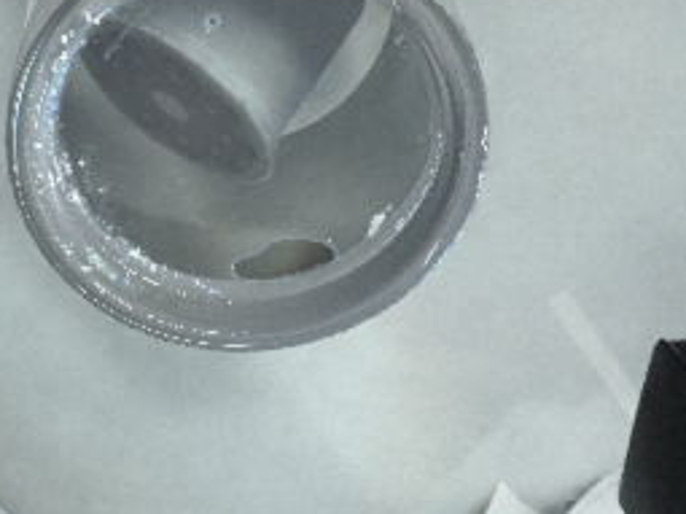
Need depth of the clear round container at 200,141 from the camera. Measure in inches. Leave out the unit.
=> 7
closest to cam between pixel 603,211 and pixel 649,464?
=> pixel 649,464
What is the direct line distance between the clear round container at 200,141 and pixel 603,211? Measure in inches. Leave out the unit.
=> 7
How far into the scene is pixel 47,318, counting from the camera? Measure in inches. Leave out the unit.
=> 12
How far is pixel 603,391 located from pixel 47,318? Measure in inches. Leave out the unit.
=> 8
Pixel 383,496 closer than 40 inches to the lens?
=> Yes.
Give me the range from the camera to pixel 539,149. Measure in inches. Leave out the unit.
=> 12
